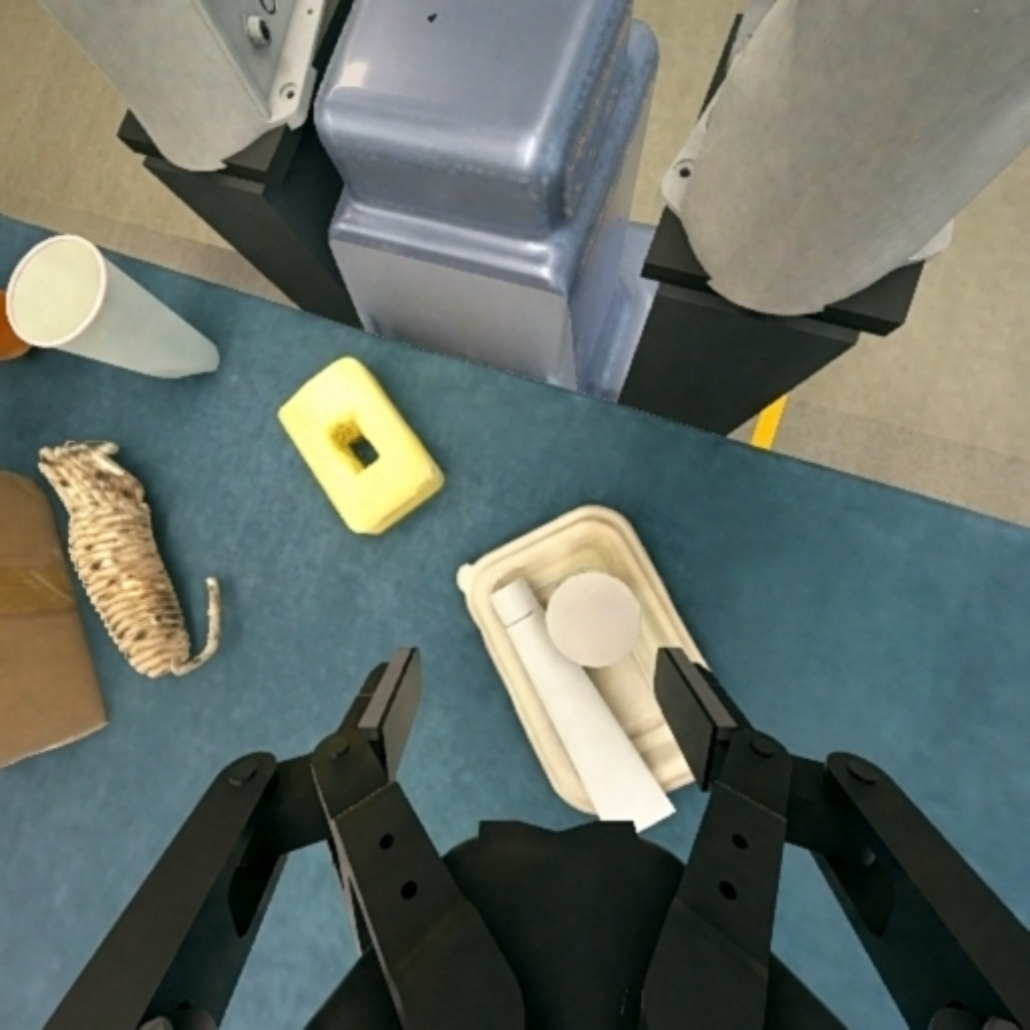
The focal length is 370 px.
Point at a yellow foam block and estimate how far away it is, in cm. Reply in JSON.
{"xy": [340, 469], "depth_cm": 25.9}
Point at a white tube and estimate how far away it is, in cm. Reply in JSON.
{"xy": [566, 695], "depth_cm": 22.7}
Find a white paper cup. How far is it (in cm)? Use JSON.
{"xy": [57, 272], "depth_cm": 25.1}
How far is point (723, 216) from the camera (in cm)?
23.1
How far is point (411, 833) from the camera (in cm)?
6.6
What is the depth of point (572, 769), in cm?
24.2
